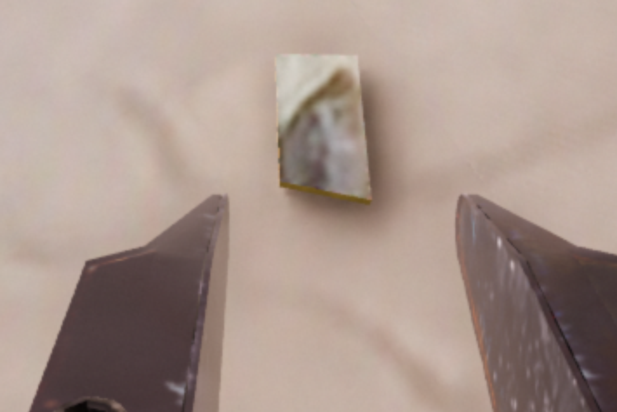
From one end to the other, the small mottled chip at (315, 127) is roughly 2.3 centimetres.
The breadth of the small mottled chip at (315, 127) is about 1.4 centimetres.
